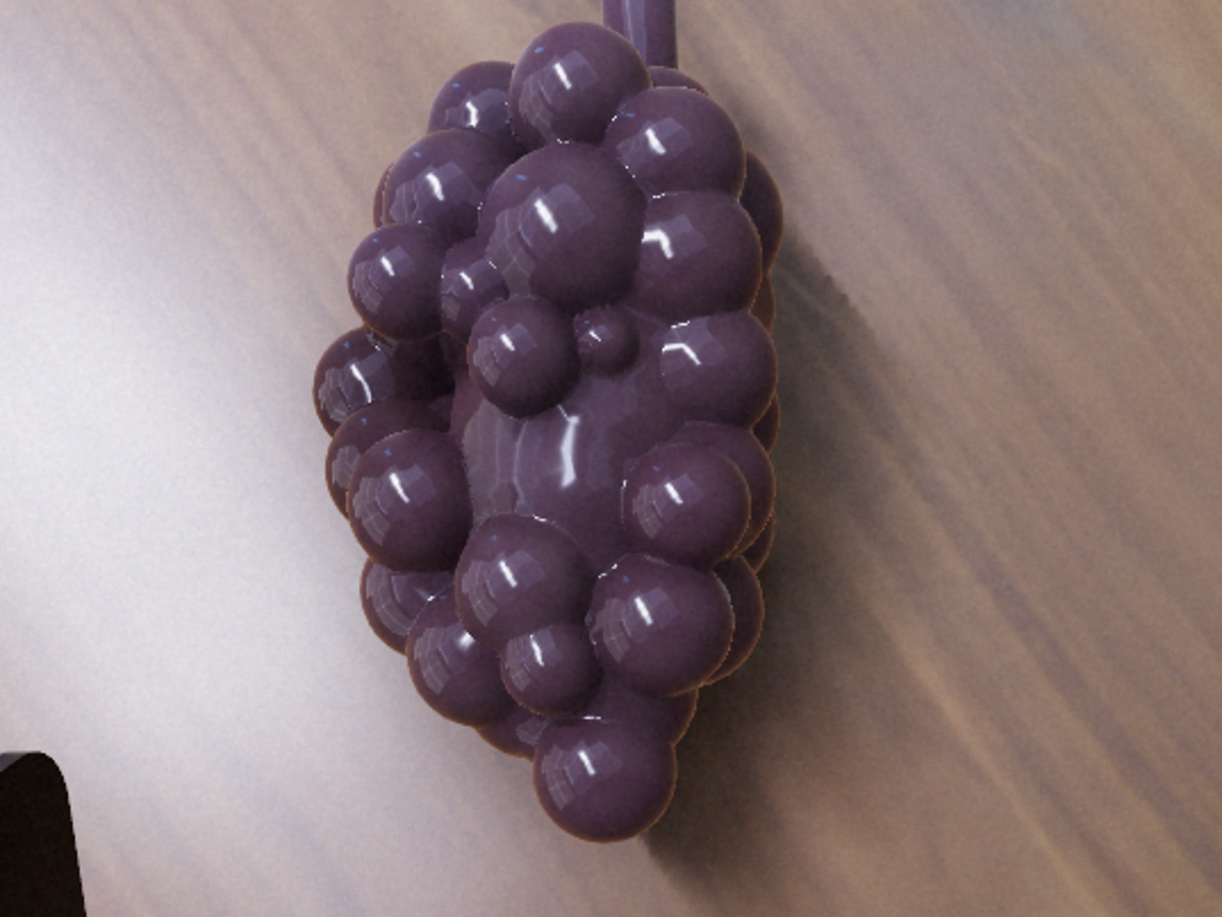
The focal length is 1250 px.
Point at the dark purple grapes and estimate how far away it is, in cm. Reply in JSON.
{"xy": [595, 533], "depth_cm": 17.7}
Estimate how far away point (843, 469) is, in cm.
22.7
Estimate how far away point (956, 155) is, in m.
0.23
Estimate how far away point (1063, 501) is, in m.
0.23
